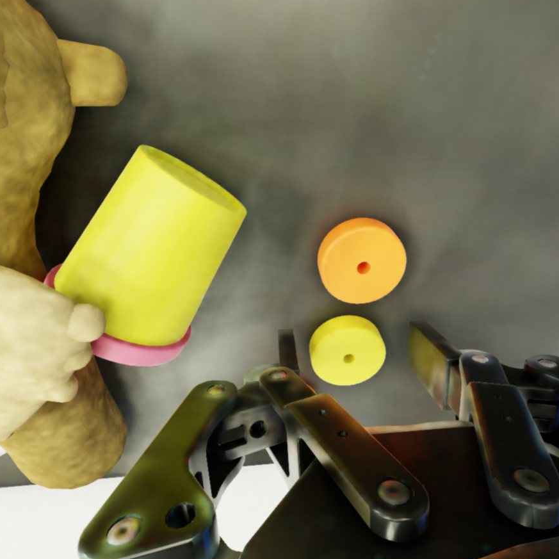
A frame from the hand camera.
Q1. Please compute the straight-line distance between the surface at (437, 287) and the yellow disc seen at (362, 349). A rough figure will do.
A1. roughly 4 cm

Q2. Now determine: the orange disc seen at (350, 248) or the yellow disc seen at (362, 349), which is farther from the camera?
A2. The yellow disc is farther.

Q3. Please identify which of the surface at (127, 25) and the surface at (508, 174) is nearest the camera.
A3. Pretty sure it's the surface at (127, 25).

Q4. Of the surface at (317, 516) and the surface at (178, 11), which sits deeper in the scene?
A4. The surface at (178, 11) is further.

Q5. Estimate the distance that separates the orange disc seen at (350, 248) and the yellow cylinder seen at (137, 242). A rough figure will do.
A5. Around 7 cm, point to point.

Q6. Looking from the camera, how much further away is the surface at (437, 287) than the yellow cylinder seen at (137, 242)? A rough figure will do.
A6. 6 cm behind.

Q7. The surface at (212, 318) and the surface at (212, 476): which is further from the camera?
A7. The surface at (212, 318) sits farther back.

Q8. Estimate the distance that separates the surface at (317, 516) and the surface at (508, 174). A rough figure will do.
A8. ~14 cm

